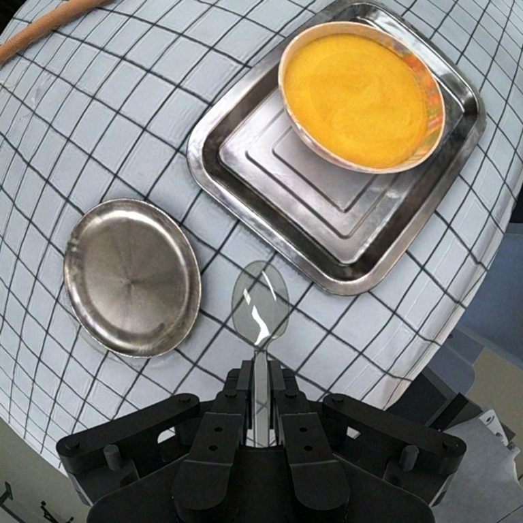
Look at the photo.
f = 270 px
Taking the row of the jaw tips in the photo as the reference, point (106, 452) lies below it.
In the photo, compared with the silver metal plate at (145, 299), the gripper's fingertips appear lower.
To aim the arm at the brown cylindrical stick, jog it 20 cm to the left and 35 cm up.
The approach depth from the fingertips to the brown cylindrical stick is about 4 cm.
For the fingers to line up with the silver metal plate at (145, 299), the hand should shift 10 cm to the left.
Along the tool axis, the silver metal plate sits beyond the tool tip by 8 cm.
